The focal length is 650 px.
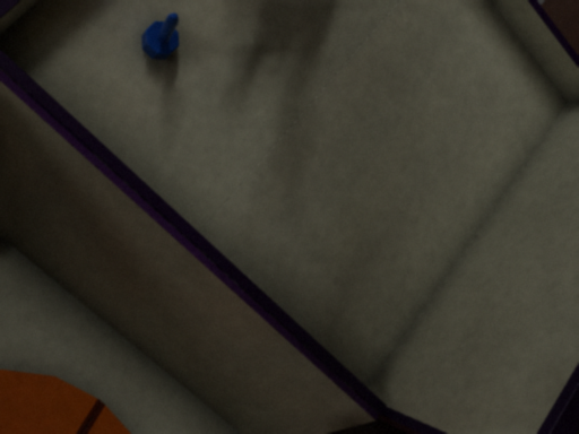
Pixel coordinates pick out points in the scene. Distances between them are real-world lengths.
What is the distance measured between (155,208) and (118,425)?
10.6 centimetres

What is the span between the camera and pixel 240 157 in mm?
304

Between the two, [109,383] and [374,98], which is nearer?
[109,383]

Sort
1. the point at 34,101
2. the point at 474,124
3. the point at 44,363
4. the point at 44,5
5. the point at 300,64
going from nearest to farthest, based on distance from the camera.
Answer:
the point at 34,101
the point at 44,5
the point at 44,363
the point at 300,64
the point at 474,124

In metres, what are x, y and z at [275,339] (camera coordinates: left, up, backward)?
(0.006, -0.054, -0.289)

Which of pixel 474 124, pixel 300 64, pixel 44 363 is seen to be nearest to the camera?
pixel 44 363

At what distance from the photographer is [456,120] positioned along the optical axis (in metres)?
0.356

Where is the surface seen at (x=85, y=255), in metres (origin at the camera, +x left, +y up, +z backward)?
(0.092, -0.018, -0.295)

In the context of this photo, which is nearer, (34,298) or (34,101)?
(34,101)

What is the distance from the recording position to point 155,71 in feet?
0.949

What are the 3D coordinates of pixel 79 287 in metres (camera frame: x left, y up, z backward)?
(0.101, -0.034, -0.314)

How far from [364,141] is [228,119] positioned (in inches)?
2.87

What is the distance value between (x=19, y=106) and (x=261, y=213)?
0.115 metres

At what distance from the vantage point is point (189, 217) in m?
0.294

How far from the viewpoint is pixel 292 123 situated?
1.036ft

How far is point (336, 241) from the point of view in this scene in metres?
0.324

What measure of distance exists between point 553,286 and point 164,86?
19.2cm

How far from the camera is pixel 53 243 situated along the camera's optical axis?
0.975 feet

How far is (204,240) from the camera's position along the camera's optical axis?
0.897ft

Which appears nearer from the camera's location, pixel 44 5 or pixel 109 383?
pixel 44 5

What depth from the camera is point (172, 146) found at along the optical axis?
291mm

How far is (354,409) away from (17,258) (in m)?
0.174

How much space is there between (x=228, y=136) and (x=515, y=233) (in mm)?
153
